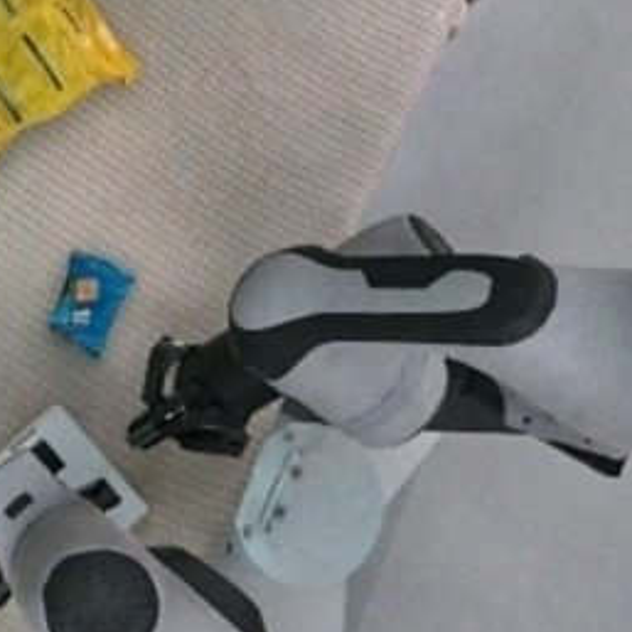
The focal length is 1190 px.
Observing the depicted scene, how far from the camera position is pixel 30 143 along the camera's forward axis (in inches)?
44.40

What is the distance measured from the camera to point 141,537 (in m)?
1.139

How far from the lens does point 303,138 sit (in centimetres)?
124.0

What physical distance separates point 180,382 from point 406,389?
0.250m

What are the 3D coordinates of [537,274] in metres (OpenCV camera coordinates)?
(0.130, -0.025, 0.712)

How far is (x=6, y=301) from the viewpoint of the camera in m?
1.108

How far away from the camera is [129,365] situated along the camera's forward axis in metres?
1.150

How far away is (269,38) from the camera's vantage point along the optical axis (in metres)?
1.233

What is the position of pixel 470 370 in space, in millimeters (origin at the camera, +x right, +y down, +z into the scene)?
(165, 57, 1293)

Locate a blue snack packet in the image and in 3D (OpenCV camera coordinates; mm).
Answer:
(94, 291), at (-211, -24, 1120)

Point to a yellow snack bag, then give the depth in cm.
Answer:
(40, 47), 108.2 cm

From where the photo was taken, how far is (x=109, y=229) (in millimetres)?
1152

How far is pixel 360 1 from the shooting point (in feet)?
4.190

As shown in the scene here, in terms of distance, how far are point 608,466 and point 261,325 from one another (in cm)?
64.3

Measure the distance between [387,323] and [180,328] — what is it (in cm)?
45.6
